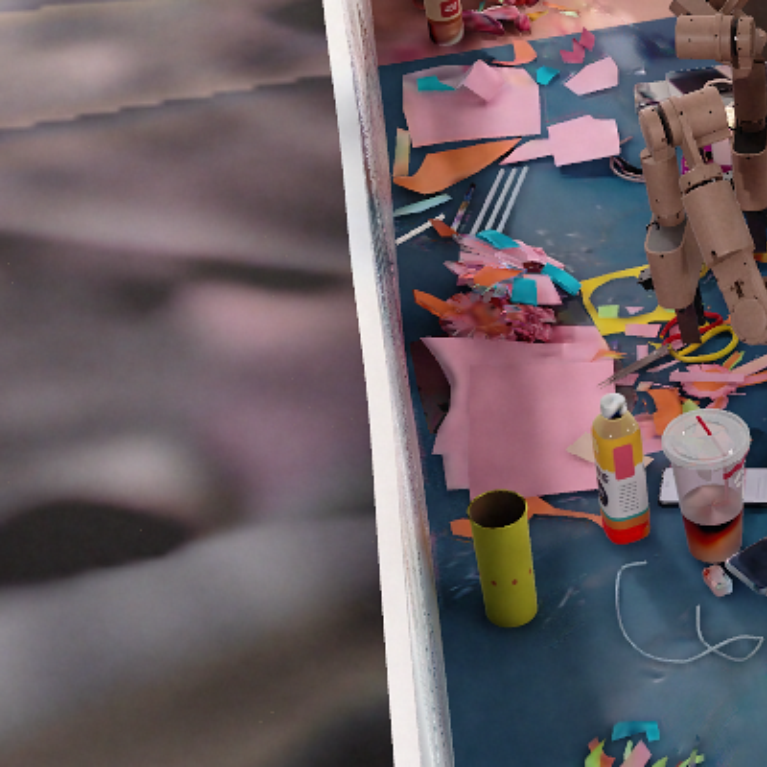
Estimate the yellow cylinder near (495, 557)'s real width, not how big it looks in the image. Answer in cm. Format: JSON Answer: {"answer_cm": 7}
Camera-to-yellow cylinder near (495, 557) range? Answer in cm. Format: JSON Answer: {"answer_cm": 367}
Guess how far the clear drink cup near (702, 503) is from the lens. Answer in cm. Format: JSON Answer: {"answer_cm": 373}
